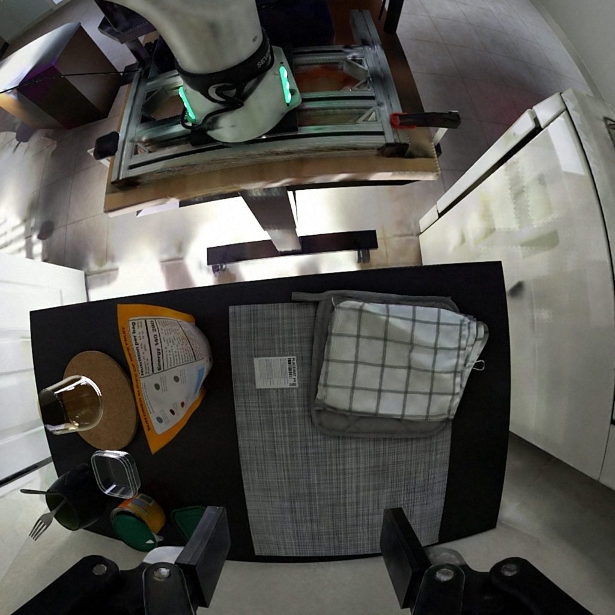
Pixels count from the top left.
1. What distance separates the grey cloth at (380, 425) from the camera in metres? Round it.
0.41
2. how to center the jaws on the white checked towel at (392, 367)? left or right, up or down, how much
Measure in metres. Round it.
right: 0.12, up: 0.02
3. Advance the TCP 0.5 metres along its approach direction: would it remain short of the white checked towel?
No
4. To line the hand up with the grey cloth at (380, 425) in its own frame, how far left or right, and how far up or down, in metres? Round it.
right: 0.11, down: 0.07
